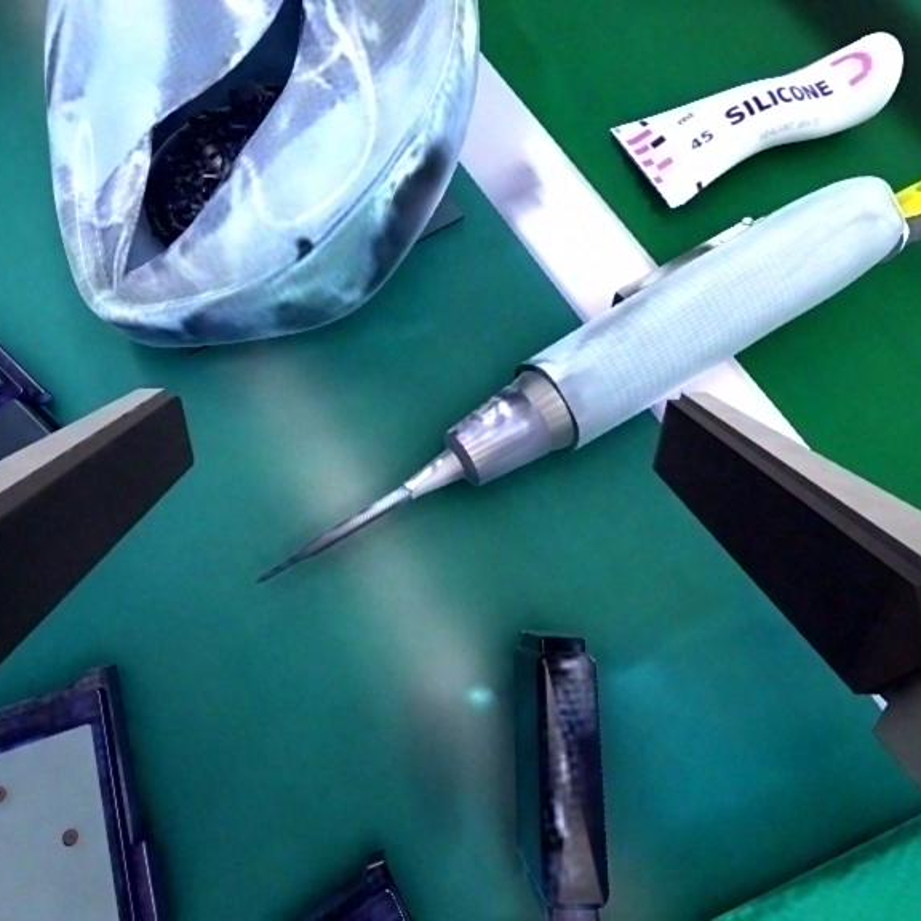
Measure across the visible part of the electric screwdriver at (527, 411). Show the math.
Physical span ≈ 24.3 cm
Edge pixels: (305, 545), (893, 192)
Span in pixels = √((893 − 305)² + (545 − 192)²) = 686 px
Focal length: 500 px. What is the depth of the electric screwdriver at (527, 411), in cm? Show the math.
Distance from the camera = focal length × physical span / span in pixels = 500 × 24.3 / 686 = 17.7 cm
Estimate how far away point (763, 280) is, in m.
0.17
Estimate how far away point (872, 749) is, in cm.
16.7
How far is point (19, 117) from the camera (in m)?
0.21
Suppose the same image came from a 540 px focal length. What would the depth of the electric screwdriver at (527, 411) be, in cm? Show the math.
Distance from the camera = focal length × physical span / span in pixels = 540 × 24.3 / 686 = 19.1 cm
